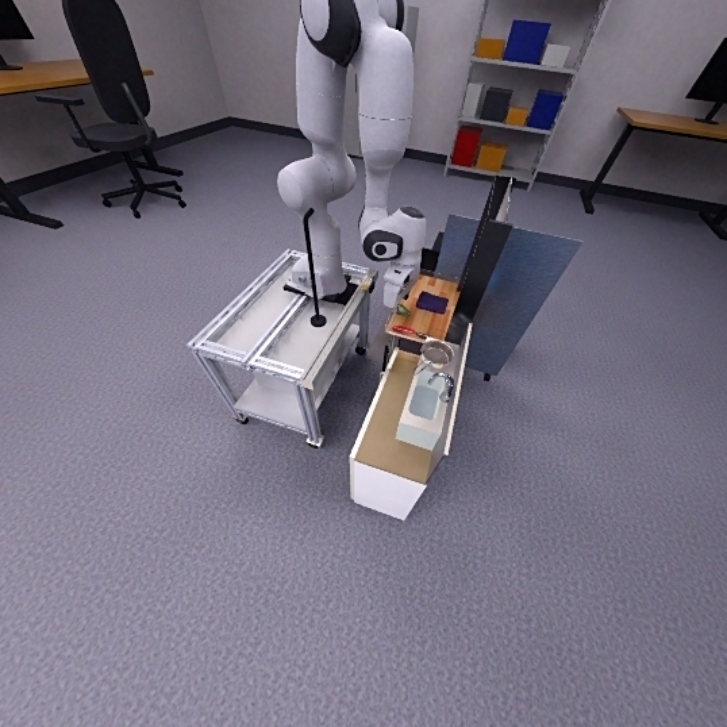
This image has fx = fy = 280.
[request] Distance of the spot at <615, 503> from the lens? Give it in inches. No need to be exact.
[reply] Roughly 41 in.
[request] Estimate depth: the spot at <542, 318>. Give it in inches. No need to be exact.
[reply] Roughly 73 in.
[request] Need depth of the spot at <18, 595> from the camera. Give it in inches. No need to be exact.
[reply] Roughly 34 in.
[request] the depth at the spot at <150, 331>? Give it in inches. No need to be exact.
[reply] Roughly 66 in.
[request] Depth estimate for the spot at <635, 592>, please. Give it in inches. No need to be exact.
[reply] Roughly 33 in.
